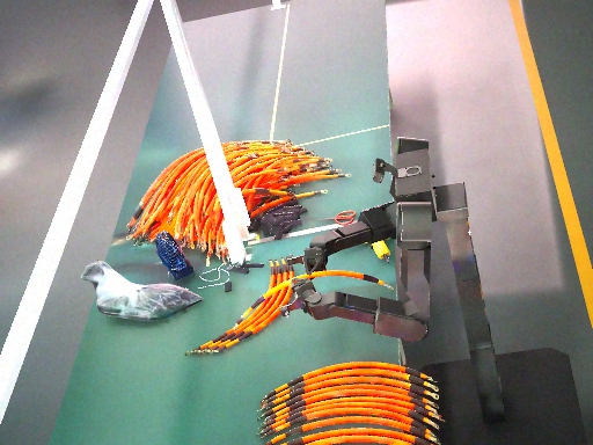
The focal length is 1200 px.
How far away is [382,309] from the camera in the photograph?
3.804 m

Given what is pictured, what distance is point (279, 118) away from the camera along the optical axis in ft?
18.286

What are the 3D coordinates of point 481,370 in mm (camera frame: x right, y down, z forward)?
(644, 515, 4175)

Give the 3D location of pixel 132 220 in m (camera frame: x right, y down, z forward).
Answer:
(-0.679, -0.007, 4.964)

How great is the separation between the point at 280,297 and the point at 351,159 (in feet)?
3.155

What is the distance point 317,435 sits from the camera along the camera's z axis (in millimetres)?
3716

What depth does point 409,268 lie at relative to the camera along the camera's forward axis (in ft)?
12.229

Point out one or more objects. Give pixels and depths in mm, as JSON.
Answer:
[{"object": "orange cable", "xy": [345, 274], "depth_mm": 4055}, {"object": "white beams", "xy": [219, 173], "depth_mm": 4437}]

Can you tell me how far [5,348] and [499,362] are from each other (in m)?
2.548

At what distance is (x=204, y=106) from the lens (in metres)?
4.441

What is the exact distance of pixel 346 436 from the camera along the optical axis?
3.681 m

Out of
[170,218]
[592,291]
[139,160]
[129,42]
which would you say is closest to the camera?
[129,42]

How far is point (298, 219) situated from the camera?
15.752ft

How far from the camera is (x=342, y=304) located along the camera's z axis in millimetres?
3827

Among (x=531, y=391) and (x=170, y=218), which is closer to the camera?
(x=531, y=391)

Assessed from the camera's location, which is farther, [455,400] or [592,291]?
[592,291]

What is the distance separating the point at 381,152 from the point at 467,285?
4.083 feet

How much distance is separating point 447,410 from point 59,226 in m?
2.076
